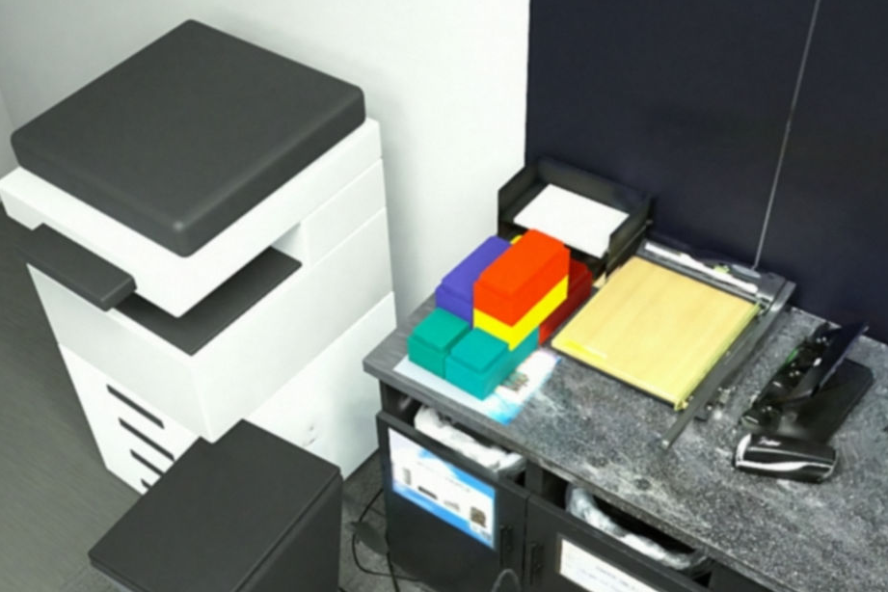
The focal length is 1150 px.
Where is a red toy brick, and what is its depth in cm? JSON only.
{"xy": [574, 300], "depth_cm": 240.2}
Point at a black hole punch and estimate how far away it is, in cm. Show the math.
Position in the image: (819, 413)
Edges: (786, 359), (853, 408)
Size in the image = sqrt((853 - 786)^2 + (408 - 359)^2) = 83 px
Real size ≈ 15.7 cm
Distance = focal length * real size / size in the image = 1150 * 15.7 / 83 = 217.5 cm
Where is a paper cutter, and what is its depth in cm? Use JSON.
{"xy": [658, 351], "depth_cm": 226.0}
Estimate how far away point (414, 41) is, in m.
2.610
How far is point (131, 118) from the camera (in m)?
2.526
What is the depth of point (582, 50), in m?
2.312
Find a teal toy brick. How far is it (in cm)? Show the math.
Position in the image: (486, 367)
Edges: (470, 331), (511, 372)
Size in the image = sqrt((511 - 470)^2 + (372 - 331)^2) = 58 px
Real size ≈ 12.1 cm
Distance = focal length * real size / size in the image = 1150 * 12.1 / 58 = 239.9 cm
